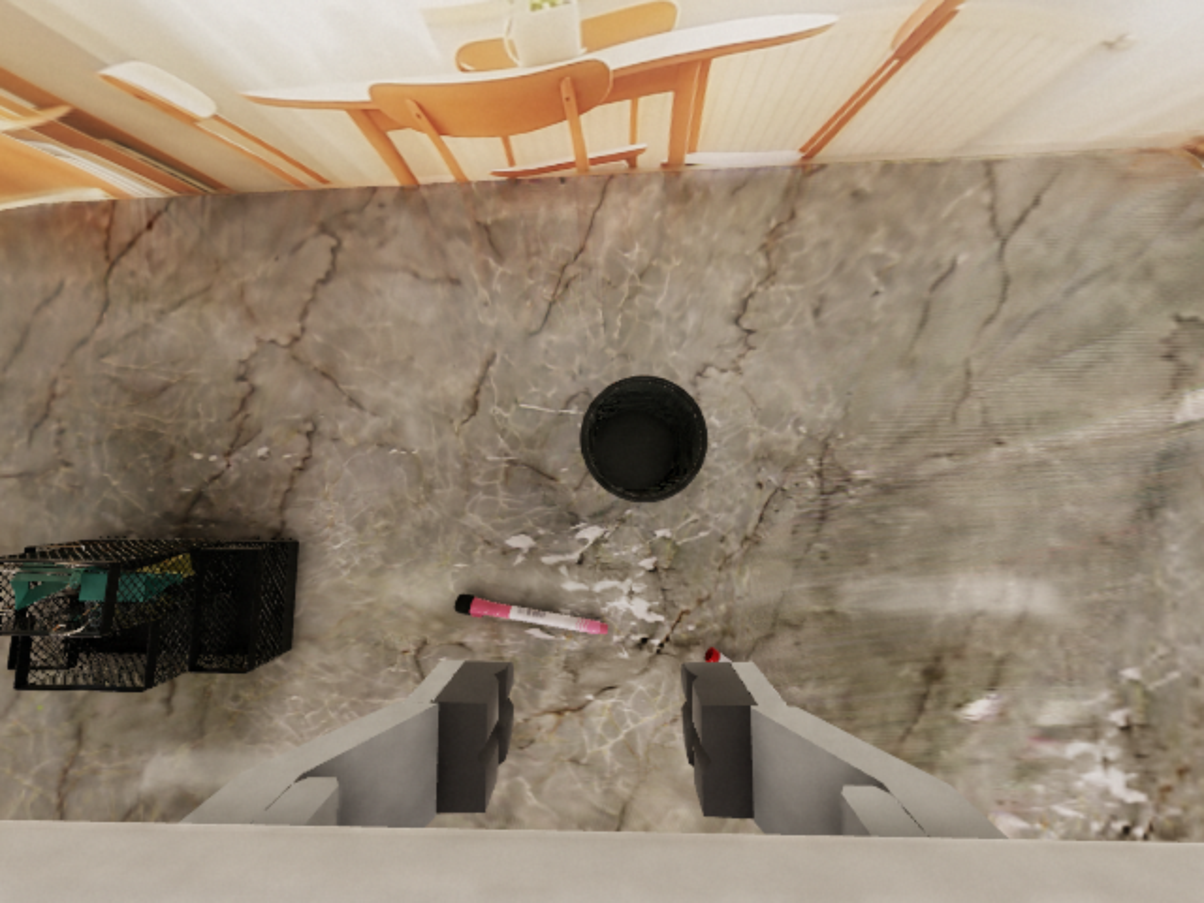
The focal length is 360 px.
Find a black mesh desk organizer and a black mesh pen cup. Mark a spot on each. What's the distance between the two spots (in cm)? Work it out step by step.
Black mesh desk organizer: at (241, 578), depth ≈ 34.0 cm
Black mesh pen cup: at (644, 433), depth ≈ 34.7 cm
Gap across the image ≈ 40.5 cm
Depth gap = 34.7 - 34.0 = 0.7 cm
Total distance = √(gap across the image² + depth gap²) = √(40.5² + 0.7²) = 40.5 cm
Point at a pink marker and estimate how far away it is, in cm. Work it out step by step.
Location: (554, 621)
Edge pixels: (509, 612), (607, 629)
Span in the image = √((607 - 509)² + (629 - 612)²) = 99 px
True span ≈ 8.9 cm
Distance from the camera = focal length · true span / span in the image = 360 · 8.9 / 99 = 32.4 cm
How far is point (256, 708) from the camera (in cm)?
33.4
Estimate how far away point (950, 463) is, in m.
0.343
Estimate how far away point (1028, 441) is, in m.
0.343
